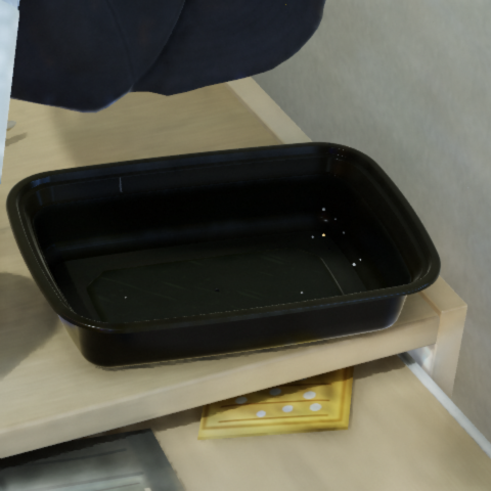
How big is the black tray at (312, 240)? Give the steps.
Physical size: about 22.6 cm
Edge pixels: (31, 275), (424, 226)
Size in the image = sqrt((424 - 31)^2 + (275 - 226)^2) = 396 px
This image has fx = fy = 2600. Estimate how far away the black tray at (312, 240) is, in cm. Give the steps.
Distance = focal length * physical size / size in the image = 2600 * 22.6 / 396 = 148.4 cm
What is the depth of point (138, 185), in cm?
146.7
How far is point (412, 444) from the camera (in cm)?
142.0
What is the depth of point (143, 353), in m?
1.377
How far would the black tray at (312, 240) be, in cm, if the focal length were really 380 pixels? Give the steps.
Distance = focal length * physical size / size in the image = 380 * 22.6 / 396 = 21.7 cm
